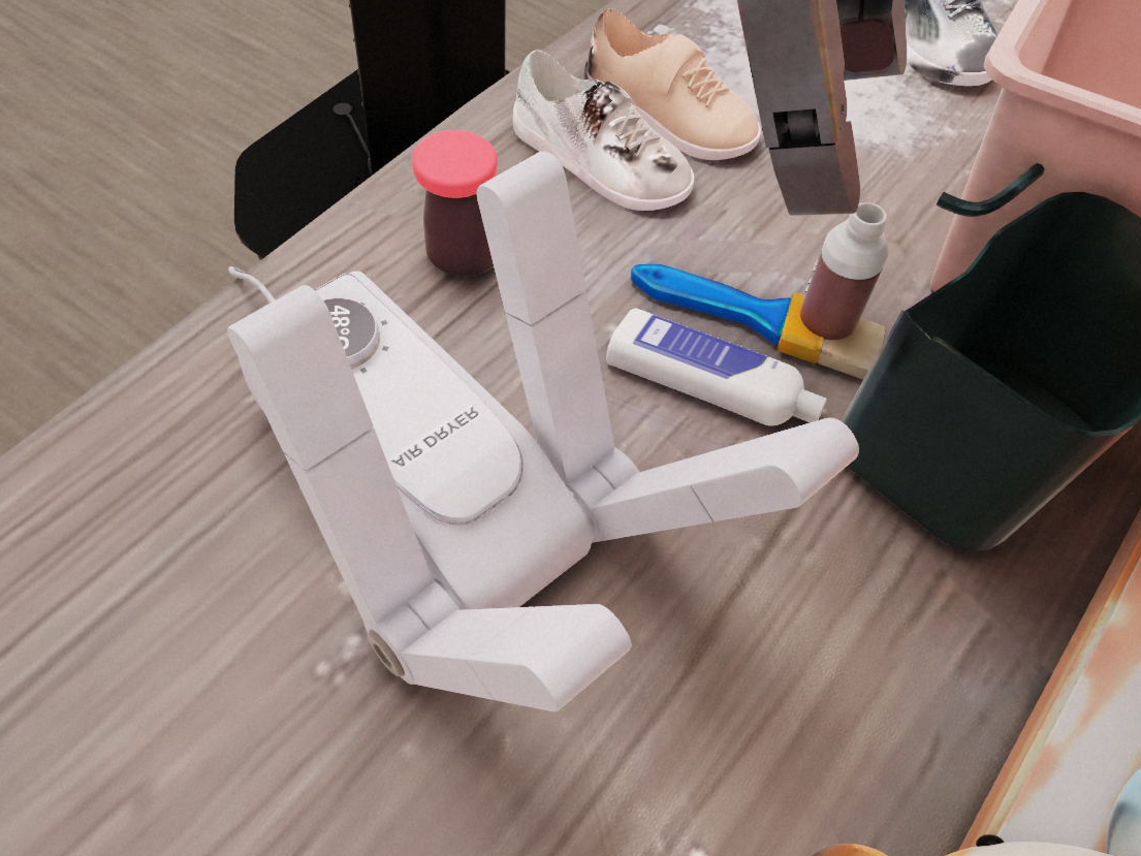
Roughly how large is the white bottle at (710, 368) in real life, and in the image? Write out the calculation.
Physical size ≈ 12.4 cm
Opposite edges: (614, 331), (796, 402)
Apparent size = sqrt((796 - 614)^2 + (402 - 331)^2) = 195 px
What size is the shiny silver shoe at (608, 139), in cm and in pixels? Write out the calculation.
Physical size ≈ 15.4 cm
Opposite edges: (518, 77), (689, 195)
Apparent size = sqrt((689 - 518)^2 + (195 - 77)^2) = 208 px
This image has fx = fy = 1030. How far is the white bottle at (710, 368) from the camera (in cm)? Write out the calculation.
Distance from the camera = focal length * physical size / apparent size = 1030 * 12.4 / 195 = 65.5 cm
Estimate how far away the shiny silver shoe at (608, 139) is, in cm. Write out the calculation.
Distance from the camera = focal length * physical size / apparent size = 1030 * 15.4 / 208 = 76.3 cm
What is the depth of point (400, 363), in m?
0.58
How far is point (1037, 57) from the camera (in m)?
0.71
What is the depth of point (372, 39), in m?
1.25
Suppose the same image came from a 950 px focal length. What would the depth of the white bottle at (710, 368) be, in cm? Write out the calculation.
Distance from the camera = focal length * physical size / apparent size = 950 * 12.4 / 195 = 60.4 cm
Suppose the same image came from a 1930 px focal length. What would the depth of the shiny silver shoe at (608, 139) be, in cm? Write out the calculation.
Distance from the camera = focal length * physical size / apparent size = 1930 * 15.4 / 208 = 142.9 cm
